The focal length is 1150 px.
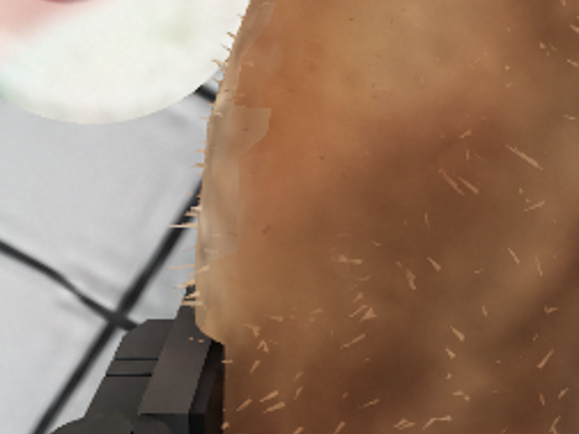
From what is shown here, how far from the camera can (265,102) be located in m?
0.119

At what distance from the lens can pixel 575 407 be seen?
124 millimetres

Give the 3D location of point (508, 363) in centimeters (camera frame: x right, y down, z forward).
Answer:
(2.3, 1.5, 11.9)

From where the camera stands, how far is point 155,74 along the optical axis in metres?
0.167

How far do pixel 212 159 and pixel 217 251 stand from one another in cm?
1.0

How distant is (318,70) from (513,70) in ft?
0.064

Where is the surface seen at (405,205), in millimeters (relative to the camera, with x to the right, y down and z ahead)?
(12, -1, 115)

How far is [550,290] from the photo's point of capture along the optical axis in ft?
0.383

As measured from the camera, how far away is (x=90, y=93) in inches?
6.65

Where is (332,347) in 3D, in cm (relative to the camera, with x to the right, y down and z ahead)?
(0.4, 1.4, 11.9)

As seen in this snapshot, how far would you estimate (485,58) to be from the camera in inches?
4.45

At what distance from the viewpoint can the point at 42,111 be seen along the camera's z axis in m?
0.170

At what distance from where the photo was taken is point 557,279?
0.381 ft

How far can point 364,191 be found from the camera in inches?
4.52
